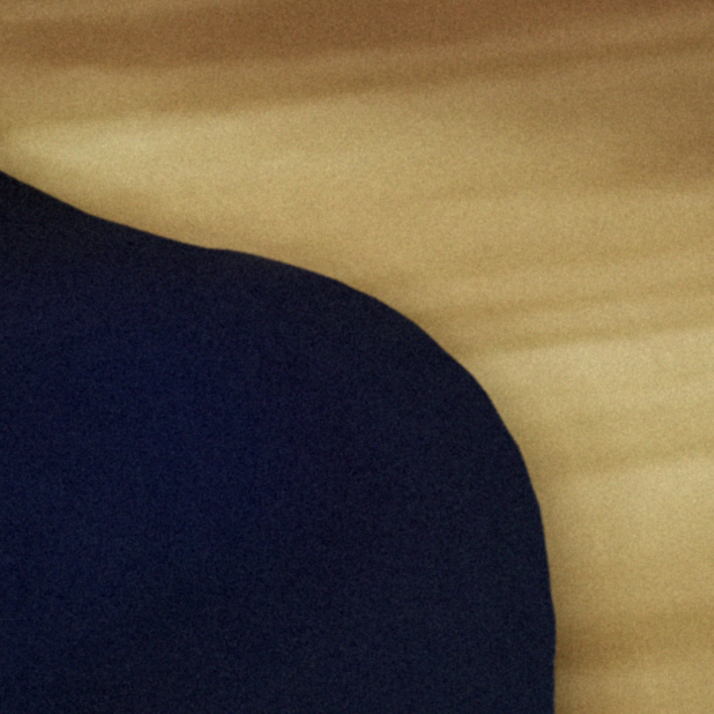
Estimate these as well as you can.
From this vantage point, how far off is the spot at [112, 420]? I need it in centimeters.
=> 23.0 centimeters
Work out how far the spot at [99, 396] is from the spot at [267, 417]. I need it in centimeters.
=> 2.4 centimeters
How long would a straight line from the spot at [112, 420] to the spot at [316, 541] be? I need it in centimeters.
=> 3.5 centimeters
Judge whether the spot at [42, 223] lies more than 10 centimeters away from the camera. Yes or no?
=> Yes
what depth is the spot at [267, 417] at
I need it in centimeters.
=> 23.2 centimeters
